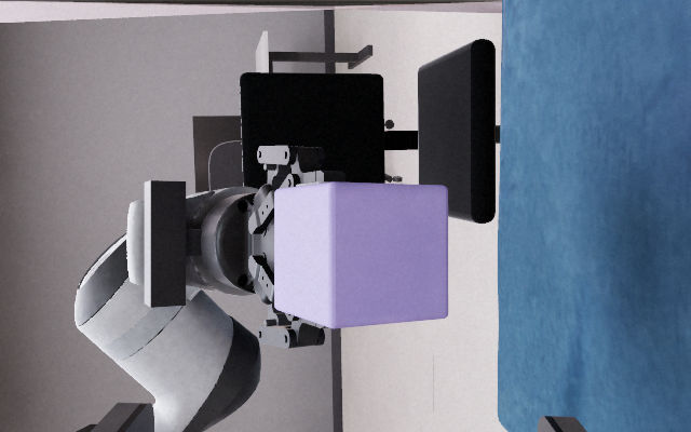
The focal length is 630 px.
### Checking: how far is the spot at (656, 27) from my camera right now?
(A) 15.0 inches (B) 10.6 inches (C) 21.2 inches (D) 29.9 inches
(C)

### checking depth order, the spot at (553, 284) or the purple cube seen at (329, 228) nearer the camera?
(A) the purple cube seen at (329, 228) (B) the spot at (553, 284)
(A)

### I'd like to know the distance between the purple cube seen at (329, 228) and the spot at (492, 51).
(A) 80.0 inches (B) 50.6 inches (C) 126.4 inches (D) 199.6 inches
(B)

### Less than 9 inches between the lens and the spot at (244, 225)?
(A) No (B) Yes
(A)

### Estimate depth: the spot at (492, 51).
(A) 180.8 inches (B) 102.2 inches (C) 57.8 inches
(C)

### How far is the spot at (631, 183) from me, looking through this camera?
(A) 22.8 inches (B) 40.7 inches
(A)

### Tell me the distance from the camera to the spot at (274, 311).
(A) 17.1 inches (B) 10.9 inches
(A)

